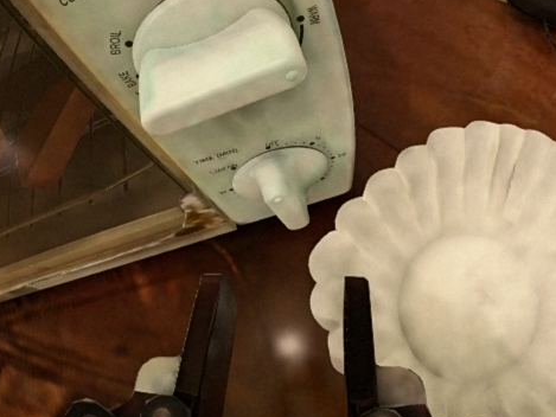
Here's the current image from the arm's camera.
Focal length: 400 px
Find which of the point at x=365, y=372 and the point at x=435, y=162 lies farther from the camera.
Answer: The point at x=435, y=162
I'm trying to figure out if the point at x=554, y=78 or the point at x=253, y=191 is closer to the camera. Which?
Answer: The point at x=253, y=191
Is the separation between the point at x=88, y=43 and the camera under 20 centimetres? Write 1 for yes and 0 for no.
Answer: 1
